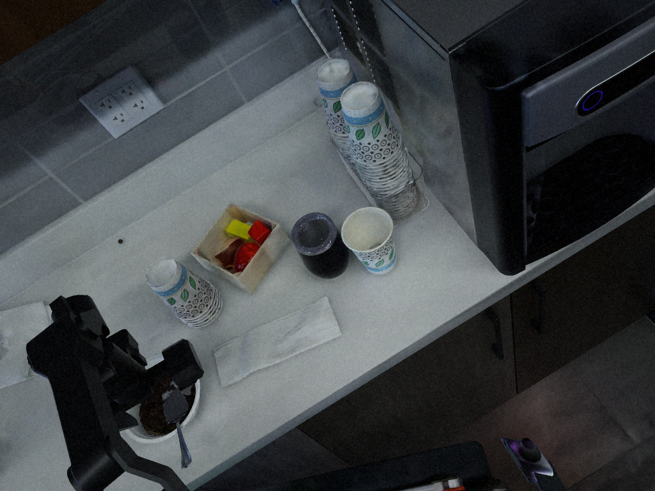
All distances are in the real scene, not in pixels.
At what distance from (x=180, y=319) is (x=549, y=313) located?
0.765m

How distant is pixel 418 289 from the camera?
100.2 cm

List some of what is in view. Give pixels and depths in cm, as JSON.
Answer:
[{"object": "utensil", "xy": [175, 404], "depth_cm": 99.2}, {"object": "light wooden box", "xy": [216, 241], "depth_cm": 115.4}, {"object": "white paper napkin", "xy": [284, 342], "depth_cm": 102.4}, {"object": "stacked paper cup", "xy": [385, 140], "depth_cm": 90.8}]

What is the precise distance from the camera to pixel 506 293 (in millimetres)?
987

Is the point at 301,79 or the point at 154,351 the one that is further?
the point at 301,79

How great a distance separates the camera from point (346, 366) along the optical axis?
3.183 ft

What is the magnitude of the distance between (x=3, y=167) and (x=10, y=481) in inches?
22.76

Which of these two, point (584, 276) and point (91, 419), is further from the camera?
point (584, 276)

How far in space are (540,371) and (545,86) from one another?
3.598ft

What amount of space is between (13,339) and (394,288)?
812 mm

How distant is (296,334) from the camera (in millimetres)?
1021

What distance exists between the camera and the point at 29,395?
3.718 feet

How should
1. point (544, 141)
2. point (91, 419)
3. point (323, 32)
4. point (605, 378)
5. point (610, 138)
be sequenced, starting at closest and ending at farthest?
point (91, 419)
point (544, 141)
point (610, 138)
point (323, 32)
point (605, 378)

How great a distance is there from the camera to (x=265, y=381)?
3.282 feet

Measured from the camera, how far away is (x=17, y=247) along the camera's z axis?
120.2 cm

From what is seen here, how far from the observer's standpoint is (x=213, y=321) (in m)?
1.094

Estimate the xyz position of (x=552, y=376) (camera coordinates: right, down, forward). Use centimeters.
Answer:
(66.1, 38.5, 168.9)

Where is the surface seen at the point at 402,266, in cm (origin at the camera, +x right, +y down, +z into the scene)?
(13.5, 3.9, 103.4)
